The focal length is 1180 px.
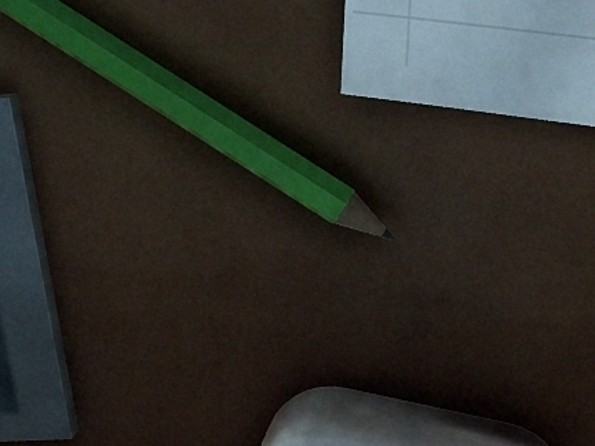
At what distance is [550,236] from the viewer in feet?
0.705

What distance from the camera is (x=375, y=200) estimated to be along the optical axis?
219 mm

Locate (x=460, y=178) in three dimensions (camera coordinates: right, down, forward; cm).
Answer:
(3.0, -0.8, 21.4)

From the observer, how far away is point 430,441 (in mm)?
214

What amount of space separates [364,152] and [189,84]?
3.4 centimetres

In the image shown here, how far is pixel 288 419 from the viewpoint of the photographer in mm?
221

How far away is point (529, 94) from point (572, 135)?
18 mm

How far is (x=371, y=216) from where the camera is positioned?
21.5 centimetres

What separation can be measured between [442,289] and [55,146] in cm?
7.8

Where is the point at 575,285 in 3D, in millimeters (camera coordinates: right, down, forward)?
(51, 11, 217)

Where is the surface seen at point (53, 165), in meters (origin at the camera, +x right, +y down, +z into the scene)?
(-0.047, -0.011, 0.229)

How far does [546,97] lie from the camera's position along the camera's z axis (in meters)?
0.194

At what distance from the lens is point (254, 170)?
214 millimetres

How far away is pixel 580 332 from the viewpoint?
0.219 m

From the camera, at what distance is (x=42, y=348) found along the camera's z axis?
23.6 centimetres
